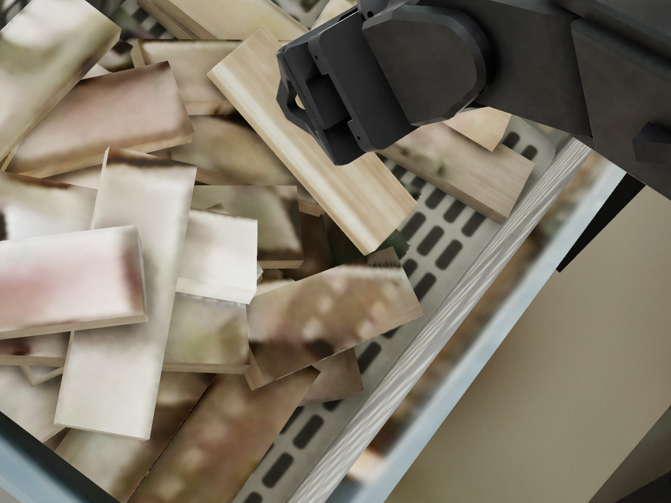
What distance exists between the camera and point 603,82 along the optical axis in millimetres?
594

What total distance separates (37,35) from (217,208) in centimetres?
14.0

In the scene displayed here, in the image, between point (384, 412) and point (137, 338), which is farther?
point (137, 338)

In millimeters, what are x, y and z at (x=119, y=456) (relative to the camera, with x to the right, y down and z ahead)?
(-119, 112, 834)

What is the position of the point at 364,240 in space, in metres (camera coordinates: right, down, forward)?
(0.018, -0.007, 0.928)

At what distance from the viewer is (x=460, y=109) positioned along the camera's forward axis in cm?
69.8

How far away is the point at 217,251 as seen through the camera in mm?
833

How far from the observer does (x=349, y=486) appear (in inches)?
26.65

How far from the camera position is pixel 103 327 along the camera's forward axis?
0.77 meters

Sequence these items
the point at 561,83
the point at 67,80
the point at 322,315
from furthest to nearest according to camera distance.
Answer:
1. the point at 322,315
2. the point at 67,80
3. the point at 561,83

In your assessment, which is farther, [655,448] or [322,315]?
[655,448]

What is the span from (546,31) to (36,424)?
35.0cm

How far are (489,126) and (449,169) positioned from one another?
1.55 inches

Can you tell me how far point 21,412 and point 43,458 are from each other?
0.15 m

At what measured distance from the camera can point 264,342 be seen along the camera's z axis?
858 mm

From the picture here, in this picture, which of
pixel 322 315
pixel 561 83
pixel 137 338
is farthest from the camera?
pixel 322 315

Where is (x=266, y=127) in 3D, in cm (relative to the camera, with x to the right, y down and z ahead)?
(-4.2, -7.5, 91.6)

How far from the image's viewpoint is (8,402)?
0.80m

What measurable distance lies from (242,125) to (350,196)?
81mm

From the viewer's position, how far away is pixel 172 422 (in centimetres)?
84.8

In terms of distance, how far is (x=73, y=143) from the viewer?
860mm

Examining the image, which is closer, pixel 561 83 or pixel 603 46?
pixel 603 46

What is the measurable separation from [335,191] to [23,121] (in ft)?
0.65
